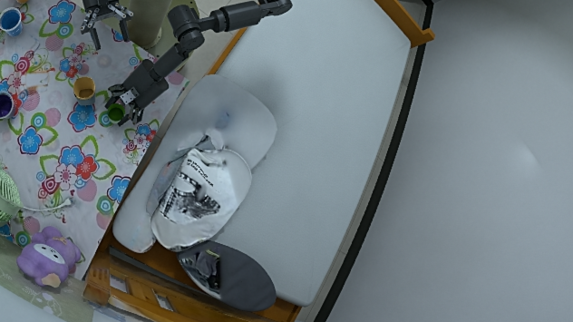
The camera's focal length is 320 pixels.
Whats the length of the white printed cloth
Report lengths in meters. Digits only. 0.425
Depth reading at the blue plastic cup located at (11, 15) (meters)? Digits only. 0.725
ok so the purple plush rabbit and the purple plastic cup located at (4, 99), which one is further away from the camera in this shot purple plastic cup
